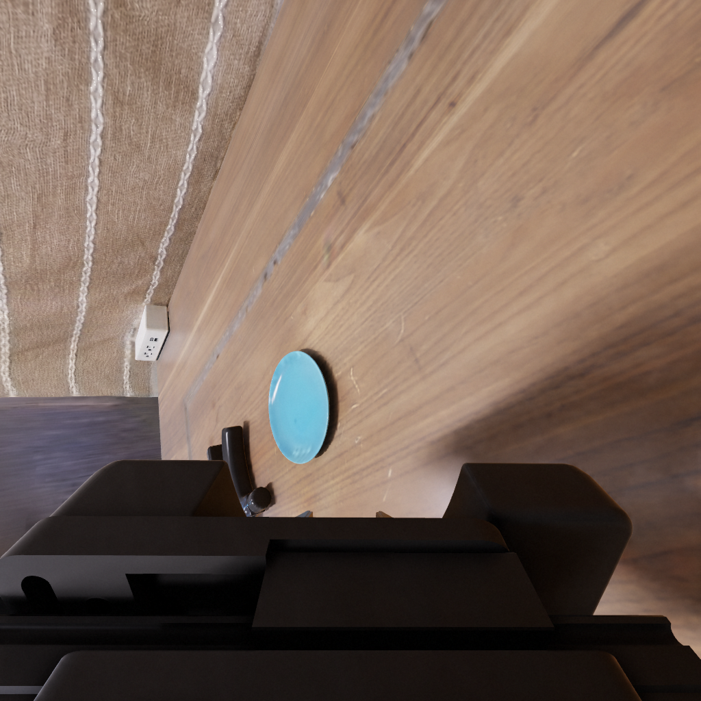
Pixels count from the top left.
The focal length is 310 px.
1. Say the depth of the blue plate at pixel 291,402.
11.7 inches
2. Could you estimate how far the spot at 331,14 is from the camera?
11.3 inches
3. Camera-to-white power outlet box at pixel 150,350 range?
29.2 inches
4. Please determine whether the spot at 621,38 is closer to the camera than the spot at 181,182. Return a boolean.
True
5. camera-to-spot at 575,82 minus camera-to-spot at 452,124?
-1.8 inches
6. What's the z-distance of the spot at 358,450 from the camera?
9.1 inches
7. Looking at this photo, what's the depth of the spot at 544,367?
5.6 inches
